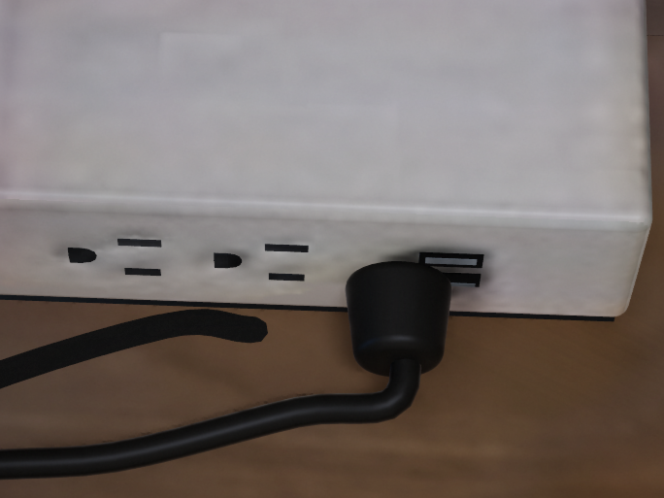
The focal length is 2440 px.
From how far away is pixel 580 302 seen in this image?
513mm

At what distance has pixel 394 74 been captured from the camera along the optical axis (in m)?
0.497

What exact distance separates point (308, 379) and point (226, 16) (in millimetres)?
79

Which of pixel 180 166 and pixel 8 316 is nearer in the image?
pixel 180 166

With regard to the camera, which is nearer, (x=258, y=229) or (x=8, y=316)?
(x=258, y=229)

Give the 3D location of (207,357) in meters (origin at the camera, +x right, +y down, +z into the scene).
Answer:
(-0.027, 0.023, 0.520)

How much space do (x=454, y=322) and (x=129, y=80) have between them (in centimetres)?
8.9

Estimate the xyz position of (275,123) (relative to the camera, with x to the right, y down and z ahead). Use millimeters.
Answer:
(-11, -25, 491)

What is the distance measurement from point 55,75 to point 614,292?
4.89 inches

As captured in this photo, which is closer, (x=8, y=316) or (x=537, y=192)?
(x=537, y=192)

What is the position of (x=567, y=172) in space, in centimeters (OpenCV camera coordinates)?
(4.7, -1.5, 48.7)

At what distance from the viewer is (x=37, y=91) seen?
1.620 ft

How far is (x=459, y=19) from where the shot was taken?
50.4cm

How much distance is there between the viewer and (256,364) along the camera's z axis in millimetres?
520

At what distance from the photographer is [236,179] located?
485mm

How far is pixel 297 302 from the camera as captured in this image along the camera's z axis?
20.38 inches

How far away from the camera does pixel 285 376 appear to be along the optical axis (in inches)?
20.42

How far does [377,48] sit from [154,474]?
0.100m

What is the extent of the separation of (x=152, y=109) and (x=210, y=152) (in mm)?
16

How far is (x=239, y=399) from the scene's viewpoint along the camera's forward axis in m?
0.516

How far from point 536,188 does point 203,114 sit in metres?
0.069
